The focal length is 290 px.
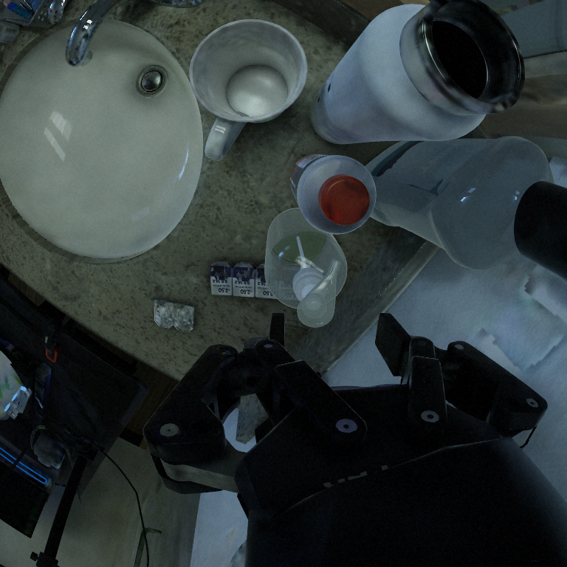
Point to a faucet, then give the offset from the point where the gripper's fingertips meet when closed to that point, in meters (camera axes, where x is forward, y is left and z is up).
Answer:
(75,45), offset (-0.001, 0.246, 0.275)

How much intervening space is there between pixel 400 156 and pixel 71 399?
2.390ft

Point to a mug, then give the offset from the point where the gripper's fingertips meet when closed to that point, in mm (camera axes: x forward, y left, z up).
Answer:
[264,53], offset (47, 47, 250)

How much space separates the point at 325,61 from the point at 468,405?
0.34 m

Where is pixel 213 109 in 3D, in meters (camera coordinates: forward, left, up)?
(0.191, 0.054, 0.135)

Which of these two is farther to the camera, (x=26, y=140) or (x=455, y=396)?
(x=26, y=140)

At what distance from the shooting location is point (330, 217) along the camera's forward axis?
0.19 metres

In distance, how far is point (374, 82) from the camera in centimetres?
9.7

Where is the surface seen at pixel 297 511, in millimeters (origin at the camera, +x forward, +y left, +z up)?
(40, -3, -40)

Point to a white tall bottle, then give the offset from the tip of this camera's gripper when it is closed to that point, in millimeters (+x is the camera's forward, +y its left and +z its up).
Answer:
(444, 81), offset (-103, -25, 92)

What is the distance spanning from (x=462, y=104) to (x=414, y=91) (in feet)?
0.07

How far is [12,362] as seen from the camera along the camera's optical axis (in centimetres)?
38.9

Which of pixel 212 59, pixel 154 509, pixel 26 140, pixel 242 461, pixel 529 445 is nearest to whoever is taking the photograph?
pixel 242 461

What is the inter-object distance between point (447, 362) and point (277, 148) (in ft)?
0.92

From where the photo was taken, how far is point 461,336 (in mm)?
205

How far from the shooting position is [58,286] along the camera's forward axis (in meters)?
0.37

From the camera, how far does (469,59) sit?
9.3cm

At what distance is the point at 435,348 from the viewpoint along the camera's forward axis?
126 mm

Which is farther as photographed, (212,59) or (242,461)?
(212,59)

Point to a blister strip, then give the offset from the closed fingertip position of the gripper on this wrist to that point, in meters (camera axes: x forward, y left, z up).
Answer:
(247,283), offset (0.193, 0.074, 0.026)

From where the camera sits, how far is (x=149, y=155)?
0.43 meters
